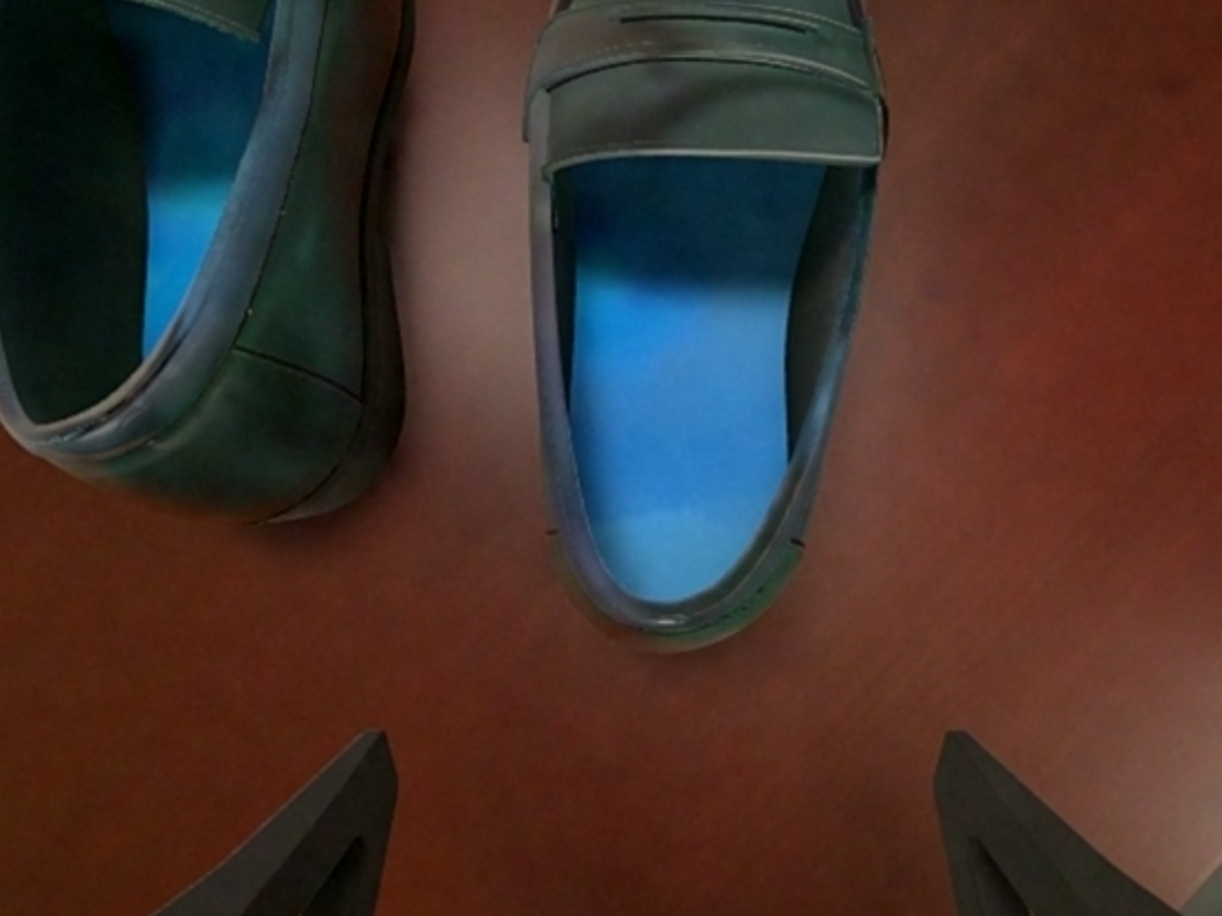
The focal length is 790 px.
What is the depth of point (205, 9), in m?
0.196
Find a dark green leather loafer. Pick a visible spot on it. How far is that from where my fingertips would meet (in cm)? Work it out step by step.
Where the fingertips would meet: at (666, 757), depth ~ 12.8 cm
Dark green leather loafer: at (683, 410), depth ~ 23.5 cm
Ahead = object depth - fingertip depth = 23.5 - 12.8 = 10.7 cm
Right of the fingertips ~ 0.6 cm
Down from the fingertips ~ -6.4 cm
Total distance = sqrt(ahead**2 + right**2 + down**2) = sqrt(10.7**2 + 0.6**2 + (-6.4)**2) = 12.5 cm
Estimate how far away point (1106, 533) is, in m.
0.262
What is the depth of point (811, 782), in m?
0.262
